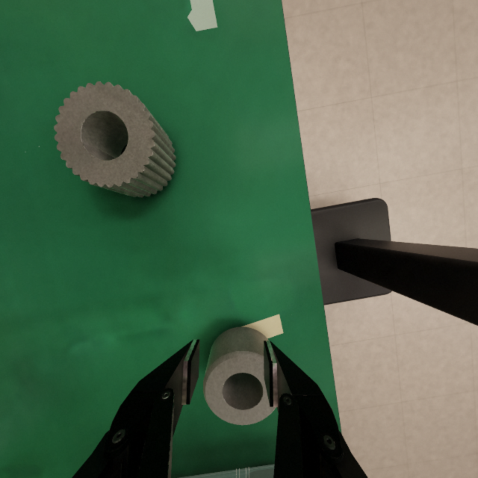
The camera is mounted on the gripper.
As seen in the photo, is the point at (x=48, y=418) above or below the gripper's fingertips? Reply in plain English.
In the photo, the point at (x=48, y=418) is below the gripper's fingertips.
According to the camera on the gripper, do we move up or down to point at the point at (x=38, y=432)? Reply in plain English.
That's a move down.
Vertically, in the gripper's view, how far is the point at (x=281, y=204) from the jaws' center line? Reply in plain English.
Just 15.0 centimeters up.
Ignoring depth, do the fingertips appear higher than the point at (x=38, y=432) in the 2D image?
Yes.
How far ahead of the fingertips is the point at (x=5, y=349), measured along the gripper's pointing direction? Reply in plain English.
Approximately 11.6 centimeters.
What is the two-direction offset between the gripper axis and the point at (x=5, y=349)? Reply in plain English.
Go 36.4 centimeters to the left and 7.3 centimeters down.
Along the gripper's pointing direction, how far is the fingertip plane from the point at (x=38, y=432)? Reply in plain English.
I'd say 13.9 centimeters.
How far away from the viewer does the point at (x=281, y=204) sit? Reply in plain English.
Estimated at 20.4 centimeters.
